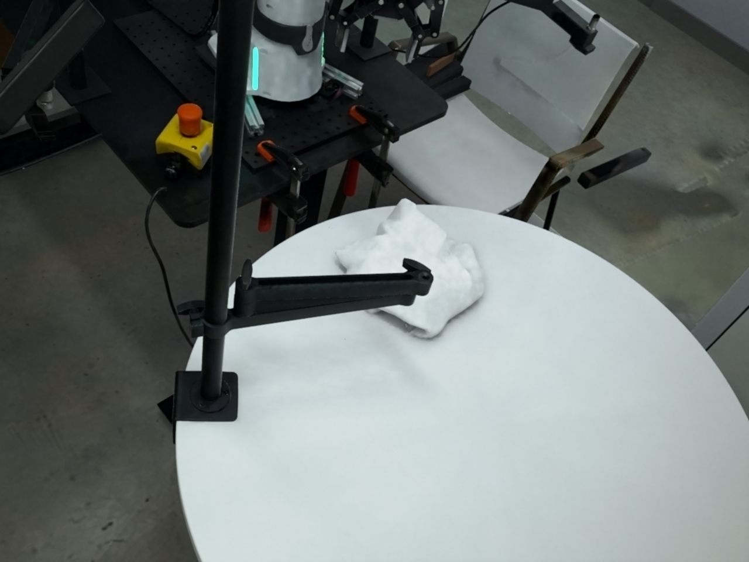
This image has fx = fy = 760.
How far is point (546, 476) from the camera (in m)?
1.085
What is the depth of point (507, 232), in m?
1.385
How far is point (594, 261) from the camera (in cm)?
138.5
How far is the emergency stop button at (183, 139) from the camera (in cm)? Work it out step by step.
Actual size ≈ 11.1 cm
Edges: (183, 173), (185, 104)
Size in pixels = √((185 - 183)² + (173 - 104)²) = 69 px
Depth = focal length × actual size / size in pixels = 760 × 11.1 / 69 = 122.3 cm
